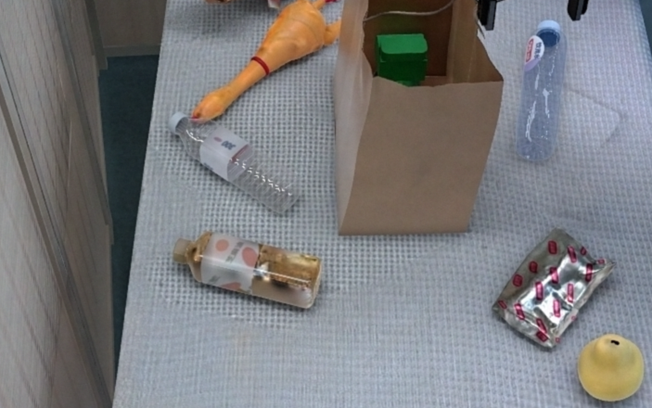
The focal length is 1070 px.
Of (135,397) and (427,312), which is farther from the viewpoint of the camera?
(427,312)

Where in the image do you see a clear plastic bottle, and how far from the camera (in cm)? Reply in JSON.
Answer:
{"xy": [263, 178], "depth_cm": 137.7}

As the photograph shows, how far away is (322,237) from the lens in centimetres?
138.4

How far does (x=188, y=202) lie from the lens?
1.412m

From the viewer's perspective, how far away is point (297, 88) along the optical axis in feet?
5.050

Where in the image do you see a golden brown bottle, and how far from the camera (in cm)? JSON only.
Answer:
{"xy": [266, 274], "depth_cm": 128.4}

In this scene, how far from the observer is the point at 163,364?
126.6cm

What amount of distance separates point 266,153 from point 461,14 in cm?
33.2

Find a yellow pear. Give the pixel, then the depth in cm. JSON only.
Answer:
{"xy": [606, 372], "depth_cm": 121.0}

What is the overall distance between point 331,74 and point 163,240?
14.48 inches

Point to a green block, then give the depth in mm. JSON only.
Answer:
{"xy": [391, 65], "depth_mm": 1432}

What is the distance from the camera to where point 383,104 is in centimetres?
119.5

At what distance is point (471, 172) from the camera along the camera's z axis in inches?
50.96

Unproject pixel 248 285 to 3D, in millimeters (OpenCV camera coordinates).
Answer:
(-94, 98, 1299)

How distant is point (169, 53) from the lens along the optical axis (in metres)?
1.576

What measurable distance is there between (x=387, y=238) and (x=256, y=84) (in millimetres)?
320

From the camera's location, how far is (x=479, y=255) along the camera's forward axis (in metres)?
1.374

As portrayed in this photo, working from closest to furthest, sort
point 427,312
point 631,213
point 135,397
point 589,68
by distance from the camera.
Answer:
1. point 135,397
2. point 427,312
3. point 631,213
4. point 589,68

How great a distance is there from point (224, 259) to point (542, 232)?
0.415 m

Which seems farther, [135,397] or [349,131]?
[349,131]

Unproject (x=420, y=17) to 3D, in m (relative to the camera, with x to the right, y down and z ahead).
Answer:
(0.127, -0.252, 1.459)

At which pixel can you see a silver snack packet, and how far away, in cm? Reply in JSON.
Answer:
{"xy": [547, 291], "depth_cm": 130.8}
